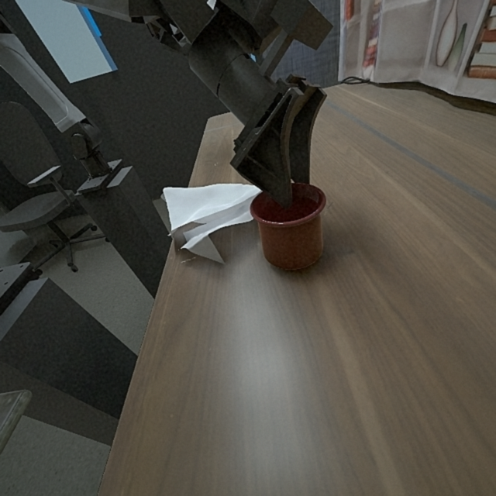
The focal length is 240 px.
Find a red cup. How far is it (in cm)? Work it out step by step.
Pixel: (278, 233)
Opposite edges: (260, 236), (320, 218)
Size in the image = sqrt((320 - 260)^2 + (236 - 218)^2) = 63 px
Actual size ≈ 7.6 cm
Depth = focal length * actual size / size in the image = 240 * 7.6 / 63 = 29.0 cm
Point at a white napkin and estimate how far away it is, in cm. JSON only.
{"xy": [193, 202], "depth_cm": 48.8}
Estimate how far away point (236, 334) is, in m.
0.27
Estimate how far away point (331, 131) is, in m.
0.65
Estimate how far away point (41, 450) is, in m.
1.02
